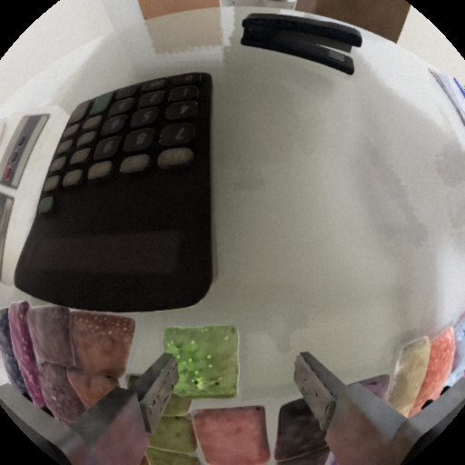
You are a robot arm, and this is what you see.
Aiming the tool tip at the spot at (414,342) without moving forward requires 0.123 meters right and 0.011 meters down.
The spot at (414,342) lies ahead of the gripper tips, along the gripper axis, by 0.006 meters.
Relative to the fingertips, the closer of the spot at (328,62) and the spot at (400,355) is the spot at (400,355).
